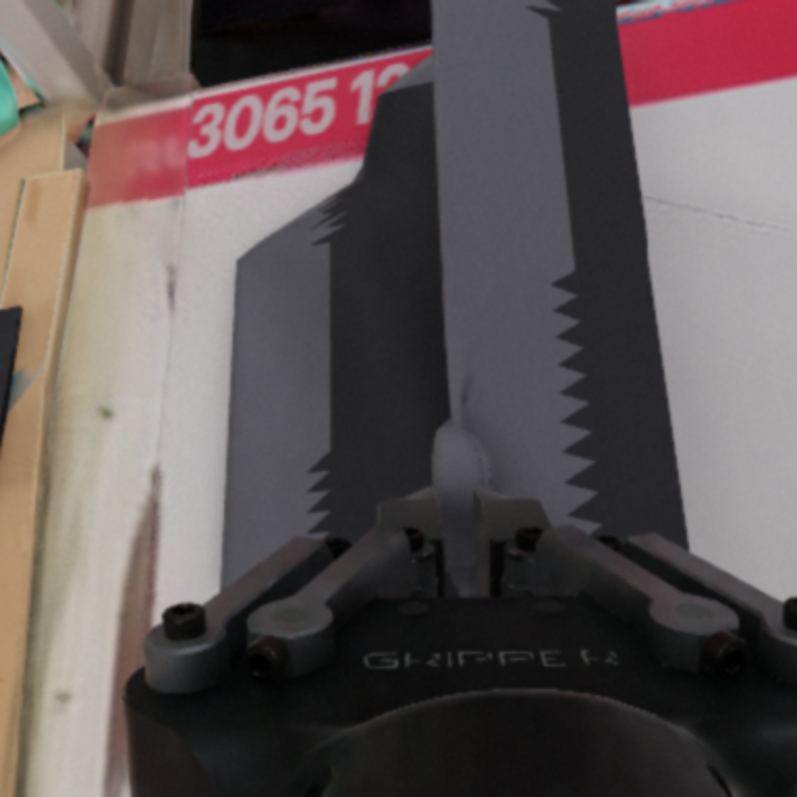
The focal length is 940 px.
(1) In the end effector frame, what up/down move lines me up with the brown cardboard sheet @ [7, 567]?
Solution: I'd say 90 millimeters down.
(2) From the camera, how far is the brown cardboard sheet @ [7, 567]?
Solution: Depth: 422 millimeters.
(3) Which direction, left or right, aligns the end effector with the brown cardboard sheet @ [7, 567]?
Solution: From what I can see, left.
